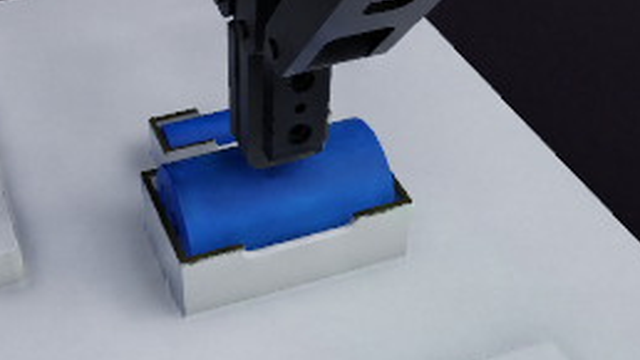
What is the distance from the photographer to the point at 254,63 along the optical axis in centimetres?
24.3

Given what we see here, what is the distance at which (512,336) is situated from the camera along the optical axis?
0.898 feet

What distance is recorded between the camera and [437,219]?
0.305m

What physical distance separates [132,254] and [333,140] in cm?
6.6

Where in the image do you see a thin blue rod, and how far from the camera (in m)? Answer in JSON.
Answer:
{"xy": [214, 130], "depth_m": 0.311}

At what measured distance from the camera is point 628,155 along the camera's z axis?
1.120 ft

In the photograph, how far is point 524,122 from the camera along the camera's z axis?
341mm

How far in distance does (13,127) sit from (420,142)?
0.433 feet

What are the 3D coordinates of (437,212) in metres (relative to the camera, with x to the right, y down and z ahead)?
(0.034, 0.009, 0.308)

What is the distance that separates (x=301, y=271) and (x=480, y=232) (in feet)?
0.184

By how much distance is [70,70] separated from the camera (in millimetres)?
355

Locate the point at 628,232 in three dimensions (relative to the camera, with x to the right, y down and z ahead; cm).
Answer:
(8.6, 1.5, 30.5)

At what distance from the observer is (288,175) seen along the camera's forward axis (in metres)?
0.271

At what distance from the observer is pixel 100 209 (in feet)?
0.992

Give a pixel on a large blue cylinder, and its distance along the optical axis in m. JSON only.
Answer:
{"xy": [269, 212], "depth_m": 0.268}
